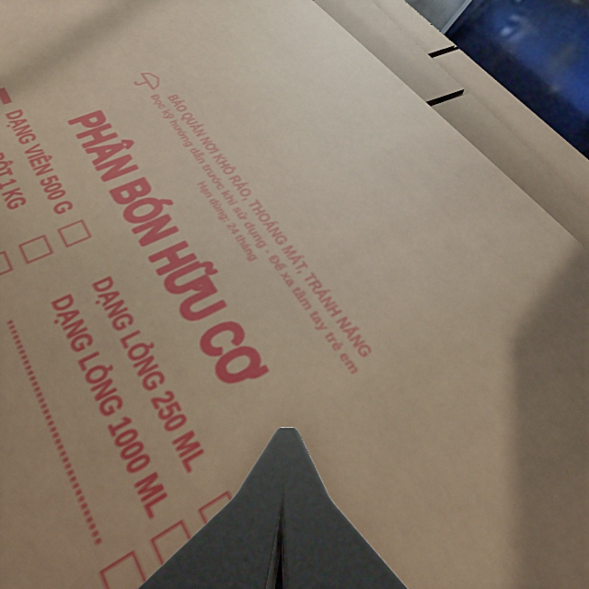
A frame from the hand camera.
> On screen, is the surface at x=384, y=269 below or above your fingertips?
above
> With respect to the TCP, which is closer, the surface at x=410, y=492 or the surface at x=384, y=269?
surface at x=410, y=492
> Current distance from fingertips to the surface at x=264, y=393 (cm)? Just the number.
2.8
